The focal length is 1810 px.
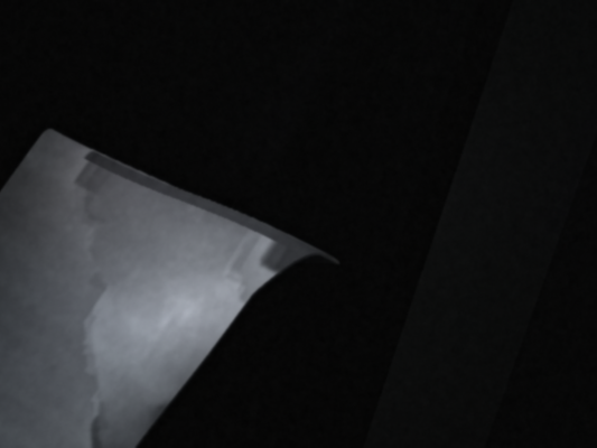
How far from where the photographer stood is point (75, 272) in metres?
2.414

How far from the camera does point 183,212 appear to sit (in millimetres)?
2434

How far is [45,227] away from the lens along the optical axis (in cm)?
245.6

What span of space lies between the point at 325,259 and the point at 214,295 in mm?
160

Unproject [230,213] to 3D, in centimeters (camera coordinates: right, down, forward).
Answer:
(-9.2, -1.4, 242.5)

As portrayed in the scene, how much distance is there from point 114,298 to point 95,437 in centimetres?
19.1

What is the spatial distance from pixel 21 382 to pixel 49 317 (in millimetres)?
96

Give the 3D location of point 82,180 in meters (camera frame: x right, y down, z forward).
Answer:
(-0.297, -0.059, 2.482)

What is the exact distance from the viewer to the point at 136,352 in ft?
7.686

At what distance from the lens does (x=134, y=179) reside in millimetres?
2470

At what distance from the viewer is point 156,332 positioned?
92.52 inches

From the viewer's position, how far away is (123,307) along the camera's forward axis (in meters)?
2.376

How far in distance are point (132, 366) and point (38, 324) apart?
147 millimetres

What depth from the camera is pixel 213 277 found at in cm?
237.7

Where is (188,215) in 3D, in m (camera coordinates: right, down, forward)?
(-0.148, -0.011, 2.430)

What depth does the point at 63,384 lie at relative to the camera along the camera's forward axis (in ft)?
7.679

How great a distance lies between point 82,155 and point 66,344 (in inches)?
11.36

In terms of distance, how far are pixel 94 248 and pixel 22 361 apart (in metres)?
0.182
